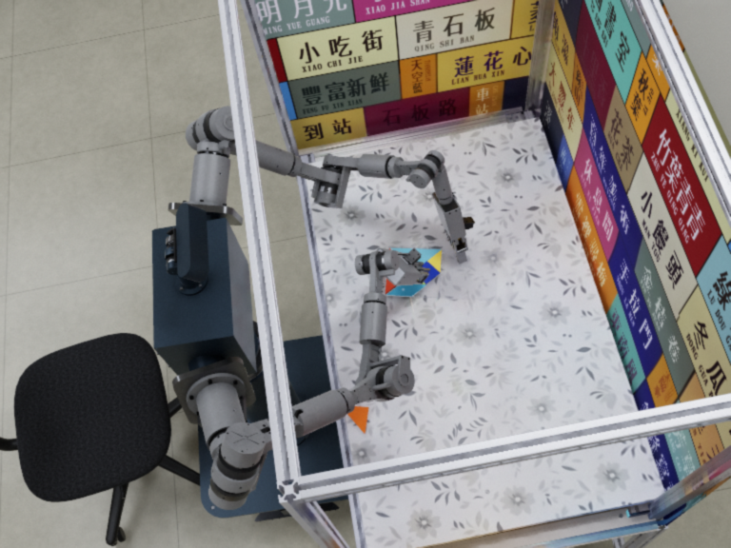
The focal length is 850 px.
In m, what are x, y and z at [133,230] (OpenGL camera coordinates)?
(-0.896, 0.167, -3.284)

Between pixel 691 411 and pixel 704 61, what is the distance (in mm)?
2242

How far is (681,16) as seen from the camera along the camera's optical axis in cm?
312.3

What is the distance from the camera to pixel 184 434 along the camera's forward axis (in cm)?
289.9

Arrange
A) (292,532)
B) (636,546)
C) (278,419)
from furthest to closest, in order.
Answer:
(292,532) → (636,546) → (278,419)

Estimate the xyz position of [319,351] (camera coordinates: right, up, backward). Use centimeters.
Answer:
(-14.7, -24.7, -270.3)

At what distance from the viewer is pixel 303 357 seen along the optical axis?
8.857ft

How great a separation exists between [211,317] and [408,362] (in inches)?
16.09

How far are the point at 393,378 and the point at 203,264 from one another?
44.6 cm

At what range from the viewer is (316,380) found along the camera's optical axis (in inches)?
104.77

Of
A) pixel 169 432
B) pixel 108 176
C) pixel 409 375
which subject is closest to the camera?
pixel 409 375

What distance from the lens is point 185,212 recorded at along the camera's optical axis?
159.7cm

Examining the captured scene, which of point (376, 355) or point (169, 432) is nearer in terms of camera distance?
point (376, 355)

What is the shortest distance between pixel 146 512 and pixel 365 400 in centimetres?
140.3

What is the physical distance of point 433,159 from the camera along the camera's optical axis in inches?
78.68

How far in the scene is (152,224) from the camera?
10.790ft

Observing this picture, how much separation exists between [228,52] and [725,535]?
2105mm

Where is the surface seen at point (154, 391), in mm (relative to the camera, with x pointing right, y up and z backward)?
(-611, -341, -2463)

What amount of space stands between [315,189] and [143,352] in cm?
78.8

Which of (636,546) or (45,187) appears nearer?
(636,546)

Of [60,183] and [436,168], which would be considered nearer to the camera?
[436,168]

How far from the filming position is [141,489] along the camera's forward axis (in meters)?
2.828

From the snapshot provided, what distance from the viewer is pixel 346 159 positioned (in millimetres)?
2136
